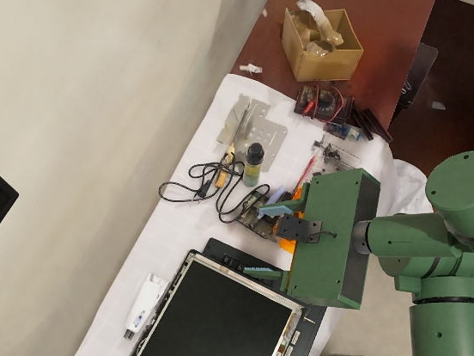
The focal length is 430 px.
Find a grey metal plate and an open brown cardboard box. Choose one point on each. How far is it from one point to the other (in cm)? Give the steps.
Grey metal plate: at (227, 131), depth ≈ 99.3 cm
Open brown cardboard box: at (313, 34), depth ≈ 104.4 cm
Offset in the image plane ≈ 32.7 cm
Depth offset = 104.4 − 99.3 = 5.1 cm
Total distance = √(offset in the image plane² + depth offset²) = √(32.7² + 5.1²) = 33.1 cm
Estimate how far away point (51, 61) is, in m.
0.59
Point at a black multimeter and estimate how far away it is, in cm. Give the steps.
Position in the image: (328, 105)
Edge pixels: (322, 120), (330, 92)
Size in the image = √((330 − 322)² + (120 − 92)²) = 29 px
Actual size ≈ 6.9 cm
Distance from the camera = focal length × actual size ÷ size in the image = 430 × 6.9 ÷ 29 = 102.3 cm
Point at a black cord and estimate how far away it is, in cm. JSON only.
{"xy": [203, 187], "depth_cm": 93.0}
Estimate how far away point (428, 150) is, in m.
1.79
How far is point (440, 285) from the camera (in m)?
0.52
